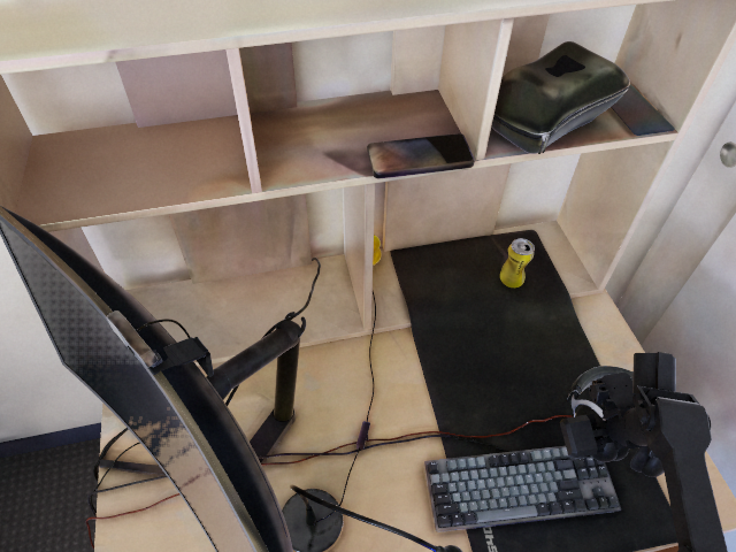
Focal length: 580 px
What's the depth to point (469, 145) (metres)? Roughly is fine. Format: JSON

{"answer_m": 1.05}

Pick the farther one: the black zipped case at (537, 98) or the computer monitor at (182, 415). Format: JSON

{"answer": "black zipped case"}

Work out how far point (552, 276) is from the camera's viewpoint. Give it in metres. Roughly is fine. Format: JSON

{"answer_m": 1.48}

